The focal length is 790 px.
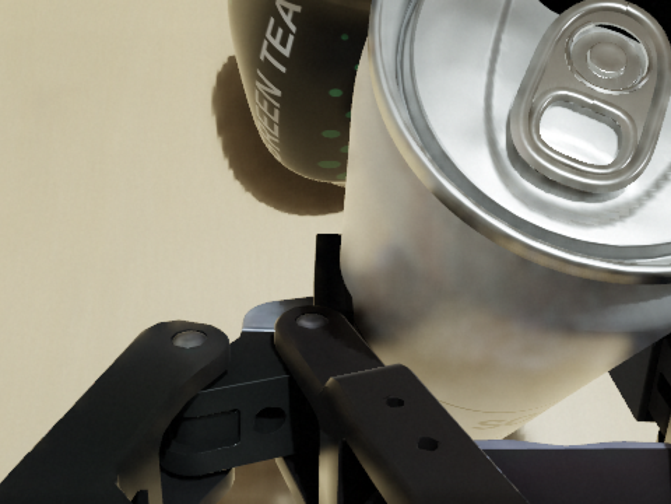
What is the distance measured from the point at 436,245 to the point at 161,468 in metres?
0.065

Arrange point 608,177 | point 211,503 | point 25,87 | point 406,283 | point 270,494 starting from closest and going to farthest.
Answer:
point 608,177 < point 406,283 < point 211,503 < point 270,494 < point 25,87

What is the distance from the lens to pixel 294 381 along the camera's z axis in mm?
120

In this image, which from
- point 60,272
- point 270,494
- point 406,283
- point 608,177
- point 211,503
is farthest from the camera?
point 60,272

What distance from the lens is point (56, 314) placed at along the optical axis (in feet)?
0.780

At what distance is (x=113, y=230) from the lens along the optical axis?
9.79 inches

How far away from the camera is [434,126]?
84 mm

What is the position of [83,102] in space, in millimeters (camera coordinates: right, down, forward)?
(-84, -50, 266)

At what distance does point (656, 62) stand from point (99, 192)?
200 mm

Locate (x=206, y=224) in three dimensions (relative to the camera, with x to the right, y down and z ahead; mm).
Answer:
(-41, -9, 250)

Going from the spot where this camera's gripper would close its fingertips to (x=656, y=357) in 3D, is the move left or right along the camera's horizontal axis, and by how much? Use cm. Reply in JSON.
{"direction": "right", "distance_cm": 2.6}

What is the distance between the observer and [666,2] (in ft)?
0.335

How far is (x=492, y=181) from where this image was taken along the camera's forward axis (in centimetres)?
8.2

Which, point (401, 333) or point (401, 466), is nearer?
point (401, 466)

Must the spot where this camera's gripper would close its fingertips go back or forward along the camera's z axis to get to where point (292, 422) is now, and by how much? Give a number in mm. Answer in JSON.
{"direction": "back", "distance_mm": 50}

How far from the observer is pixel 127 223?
25.0cm

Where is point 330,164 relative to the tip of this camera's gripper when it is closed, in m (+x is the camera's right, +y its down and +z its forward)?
(-0.031, -0.029, 0.049)

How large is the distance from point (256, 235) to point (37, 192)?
7.1cm

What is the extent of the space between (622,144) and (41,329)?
196 millimetres

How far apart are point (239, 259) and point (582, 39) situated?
0.558ft

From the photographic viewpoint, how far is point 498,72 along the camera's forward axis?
87 mm

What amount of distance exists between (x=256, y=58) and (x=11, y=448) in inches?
4.99

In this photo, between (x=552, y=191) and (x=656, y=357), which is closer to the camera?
(x=552, y=191)

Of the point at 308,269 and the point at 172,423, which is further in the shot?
the point at 308,269

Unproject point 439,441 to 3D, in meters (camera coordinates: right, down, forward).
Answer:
(0.012, 0.022, 0.089)

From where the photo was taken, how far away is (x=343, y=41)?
7.16 inches

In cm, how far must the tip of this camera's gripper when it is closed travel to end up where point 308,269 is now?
8.1
